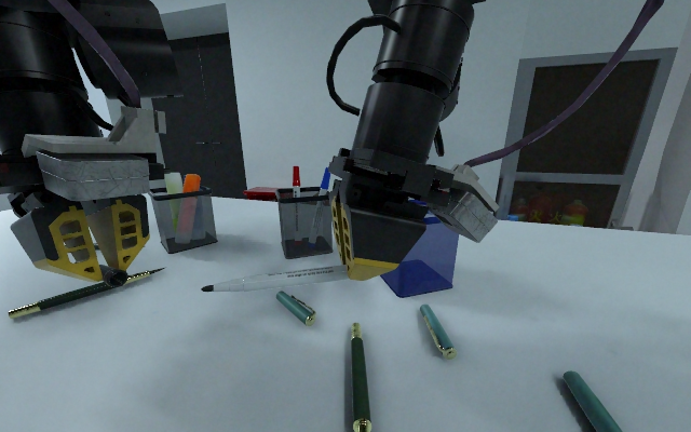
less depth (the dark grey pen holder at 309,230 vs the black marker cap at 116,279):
black marker cap
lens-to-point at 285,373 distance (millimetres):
203
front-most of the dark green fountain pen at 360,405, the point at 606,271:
dark green fountain pen at 360,405
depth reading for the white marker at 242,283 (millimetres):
185
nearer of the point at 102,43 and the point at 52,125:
point at 102,43
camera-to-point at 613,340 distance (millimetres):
235
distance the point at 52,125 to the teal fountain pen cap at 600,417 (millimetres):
420
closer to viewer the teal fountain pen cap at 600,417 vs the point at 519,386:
teal fountain pen cap at 600,417
